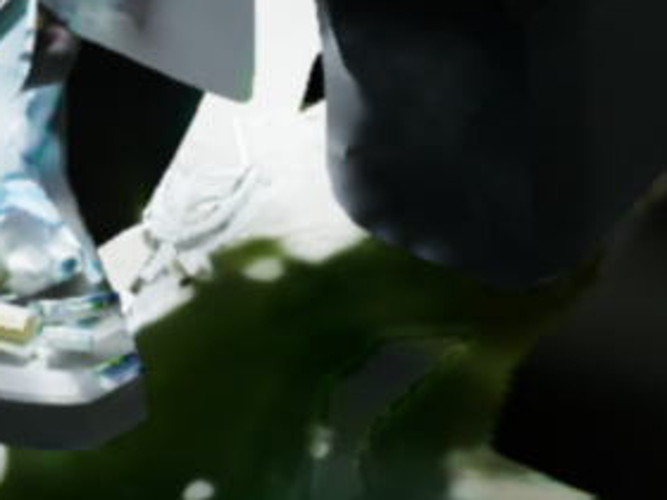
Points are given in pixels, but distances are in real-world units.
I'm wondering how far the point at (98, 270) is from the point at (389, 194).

roughly 0.28 m

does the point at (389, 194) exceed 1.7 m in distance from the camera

Yes

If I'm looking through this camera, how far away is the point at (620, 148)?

Depth: 3.88 m.

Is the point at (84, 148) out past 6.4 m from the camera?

No

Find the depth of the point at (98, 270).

I'd say 3.71 m.

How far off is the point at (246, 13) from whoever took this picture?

The camera is 3.52 m from the point at (246, 13).

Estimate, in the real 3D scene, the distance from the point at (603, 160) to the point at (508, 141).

Roughly 0.11 m.

